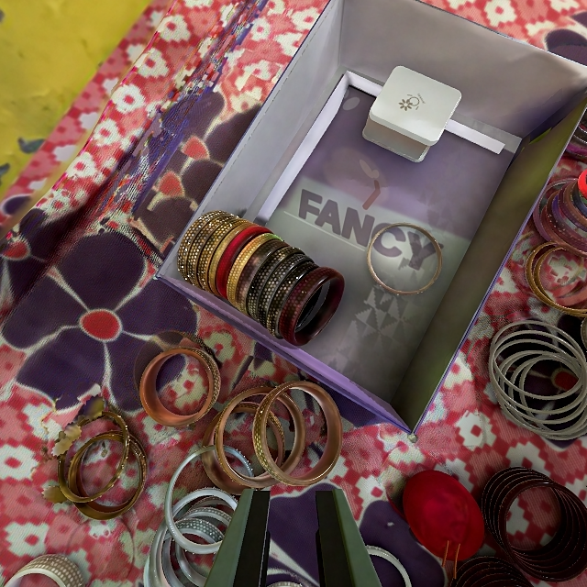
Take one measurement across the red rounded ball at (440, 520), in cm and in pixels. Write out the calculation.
True size ~ 5.0 cm
Edges: (419, 540), (471, 494)
Apparent size = sqrt((471 - 419)**2 + (540 - 494)**2) = 69 px
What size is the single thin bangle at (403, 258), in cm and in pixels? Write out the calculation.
True size ~ 6.6 cm
Edges: (377, 232), (430, 285)
Apparent size = sqrt((430 - 377)**2 + (285 - 232)**2) = 75 px
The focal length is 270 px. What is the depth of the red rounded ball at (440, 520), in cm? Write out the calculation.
Distance from the camera = focal length * true size / apparent size = 270 * 5.0 / 69 = 19.6 cm
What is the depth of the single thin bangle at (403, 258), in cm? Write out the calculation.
Distance from the camera = focal length * true size / apparent size = 270 * 6.6 / 75 = 23.8 cm
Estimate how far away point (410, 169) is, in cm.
25.6
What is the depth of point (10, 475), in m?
0.238
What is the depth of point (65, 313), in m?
0.256
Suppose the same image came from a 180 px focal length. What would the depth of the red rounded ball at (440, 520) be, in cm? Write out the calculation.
Distance from the camera = focal length * true size / apparent size = 180 * 5.0 / 69 = 13.0 cm
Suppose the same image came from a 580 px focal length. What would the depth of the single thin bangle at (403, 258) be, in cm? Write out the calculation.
Distance from the camera = focal length * true size / apparent size = 580 * 6.6 / 75 = 51.0 cm
